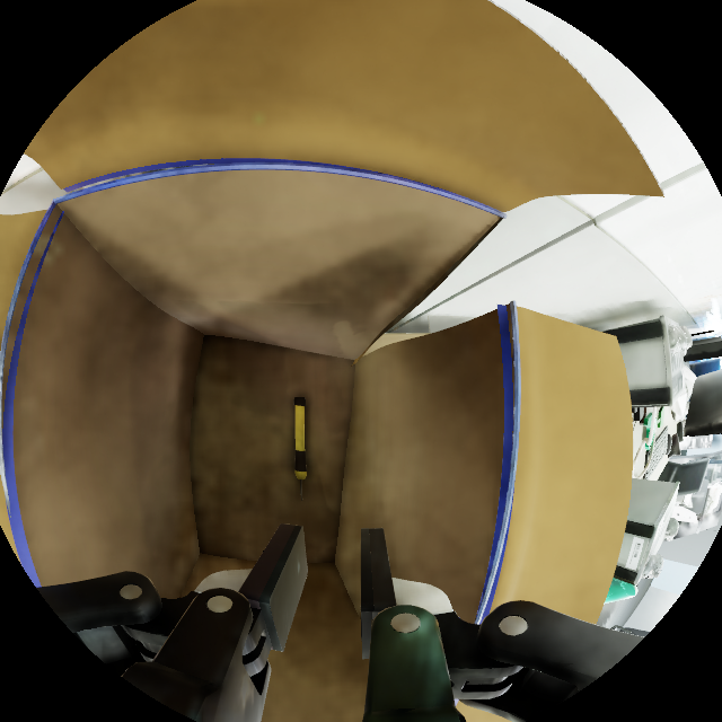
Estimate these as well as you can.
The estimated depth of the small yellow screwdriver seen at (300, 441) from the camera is 0.255 metres.
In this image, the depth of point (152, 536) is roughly 0.122 metres.
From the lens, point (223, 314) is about 0.156 metres away.
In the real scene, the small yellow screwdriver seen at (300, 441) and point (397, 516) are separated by 0.132 metres, point to point.
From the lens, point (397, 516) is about 0.154 metres away.
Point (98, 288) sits 0.077 metres from the camera.
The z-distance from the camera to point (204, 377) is 0.244 metres.
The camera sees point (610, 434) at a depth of 0.072 metres.
